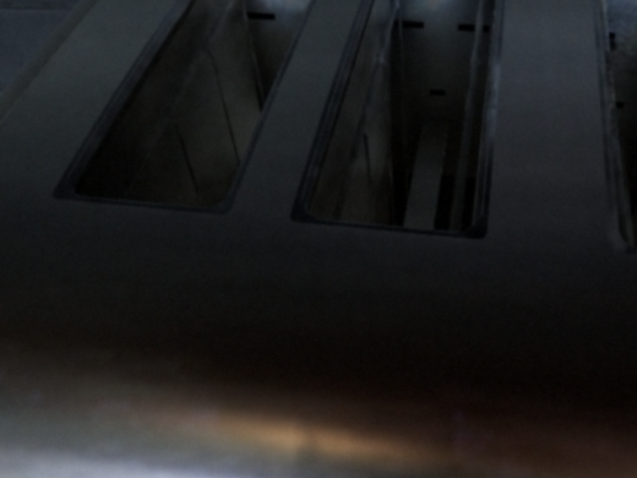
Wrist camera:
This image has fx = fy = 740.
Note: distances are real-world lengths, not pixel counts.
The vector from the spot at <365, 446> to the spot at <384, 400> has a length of 0.3 inches.
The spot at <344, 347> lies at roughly 5.3 inches from the camera.
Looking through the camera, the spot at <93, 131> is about 7.1 inches away.
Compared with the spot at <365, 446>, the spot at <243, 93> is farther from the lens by 6.2 inches.
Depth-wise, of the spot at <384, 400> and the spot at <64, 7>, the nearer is the spot at <384, 400>.
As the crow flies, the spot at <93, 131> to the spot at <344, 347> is 3.4 inches.
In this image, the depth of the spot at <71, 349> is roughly 5.6 inches.
